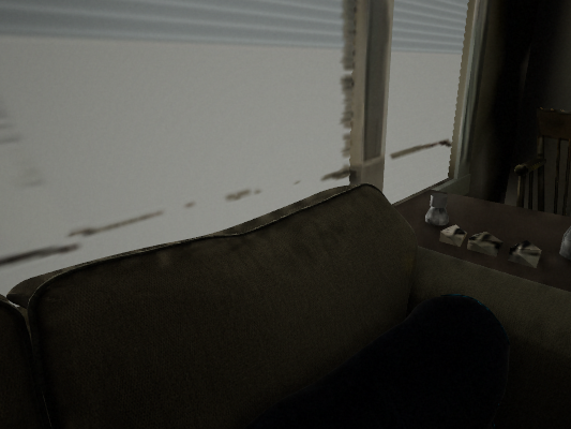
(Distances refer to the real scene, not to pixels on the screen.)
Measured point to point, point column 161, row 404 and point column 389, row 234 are 45.4 cm apart.
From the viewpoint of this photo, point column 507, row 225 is 108.5 cm away.
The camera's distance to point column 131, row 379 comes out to 44.7 cm.
